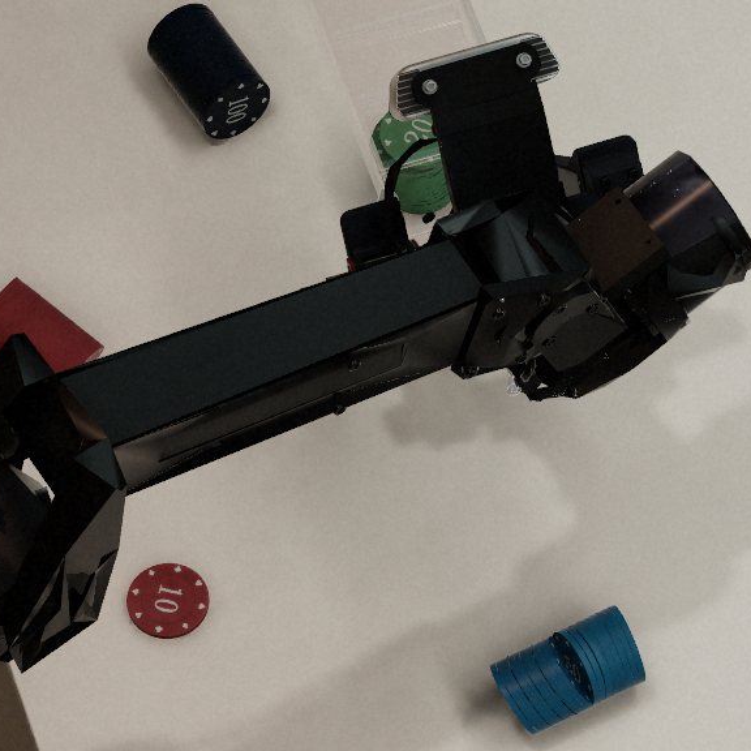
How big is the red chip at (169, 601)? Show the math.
True size ≈ 3.9 cm
Opposite edges: (126, 601), (209, 601)
Apparent size = 209 − 126 = 83 px
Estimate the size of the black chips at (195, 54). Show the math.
True size ≈ 6.8 cm
Opposite edges: (166, 15), (250, 126)
Apparent size = √((250 − 166)² + (126 − 15)²) = 139 px
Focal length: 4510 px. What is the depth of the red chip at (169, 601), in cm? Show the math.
Depth = focal length × true size / apparent size = 4510 × 3.9 / 83 = 211.9 cm
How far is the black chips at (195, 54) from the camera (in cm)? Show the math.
Depth = focal length × true size / apparent size = 4510 × 6.8 / 139 = 220.6 cm
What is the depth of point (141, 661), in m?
2.111
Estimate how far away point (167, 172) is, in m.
2.237
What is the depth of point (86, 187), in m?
2.231
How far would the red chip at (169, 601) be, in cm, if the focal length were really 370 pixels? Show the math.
Depth = focal length × true size / apparent size = 370 × 3.9 / 83 = 17.4 cm
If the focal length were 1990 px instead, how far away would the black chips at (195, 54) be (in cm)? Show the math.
Depth = focal length × true size / apparent size = 1990 × 6.8 / 139 = 97.4 cm
